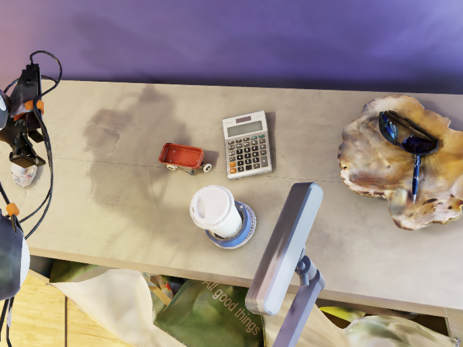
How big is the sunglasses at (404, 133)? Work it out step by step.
True size ~ 13.3 cm
Opposite edges: (377, 119), (437, 150)
Apparent size = sqrt((437 - 377)**2 + (150 - 119)**2) = 68 px
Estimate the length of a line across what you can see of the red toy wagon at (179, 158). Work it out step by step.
True size ~ 11.6 cm
Opposite edges: (160, 155), (209, 163)
Apparent size = sqrt((209 - 160)**2 + (163 - 155)**2) = 50 px
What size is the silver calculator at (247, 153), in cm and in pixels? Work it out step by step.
True size ~ 14.7 cm
Opposite edges: (243, 113), (250, 176)
Apparent size = sqrt((250 - 243)**2 + (176 - 113)**2) = 63 px
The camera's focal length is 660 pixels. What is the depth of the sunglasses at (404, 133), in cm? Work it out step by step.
Distance = focal length * true size / apparent size = 660 * 13.3 / 68 = 129.1 cm
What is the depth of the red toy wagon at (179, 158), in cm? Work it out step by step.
Distance = focal length * true size / apparent size = 660 * 11.6 / 50 = 153.1 cm
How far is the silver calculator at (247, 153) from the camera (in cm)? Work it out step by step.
Distance = focal length * true size / apparent size = 660 * 14.7 / 63 = 154.0 cm
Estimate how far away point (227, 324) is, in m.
1.893
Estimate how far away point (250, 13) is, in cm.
134.7
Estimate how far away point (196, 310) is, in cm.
178.5
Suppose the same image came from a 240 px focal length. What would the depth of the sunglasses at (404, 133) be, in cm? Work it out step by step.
Distance = focal length * true size / apparent size = 240 * 13.3 / 68 = 46.9 cm
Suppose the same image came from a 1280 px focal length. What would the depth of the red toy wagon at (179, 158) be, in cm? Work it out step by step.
Distance = focal length * true size / apparent size = 1280 * 11.6 / 50 = 297.0 cm
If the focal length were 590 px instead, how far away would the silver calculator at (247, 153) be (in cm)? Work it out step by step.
Distance = focal length * true size / apparent size = 590 * 14.7 / 63 = 137.7 cm
